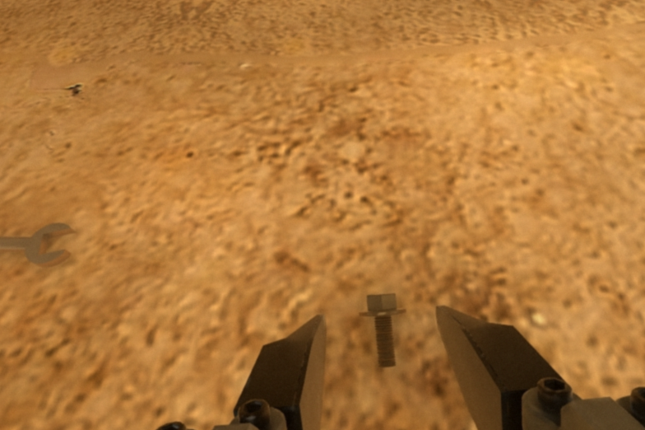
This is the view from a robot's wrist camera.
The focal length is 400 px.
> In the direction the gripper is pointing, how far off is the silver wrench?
~64 mm
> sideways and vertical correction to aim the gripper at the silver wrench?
left by 168 mm / up by 10 mm
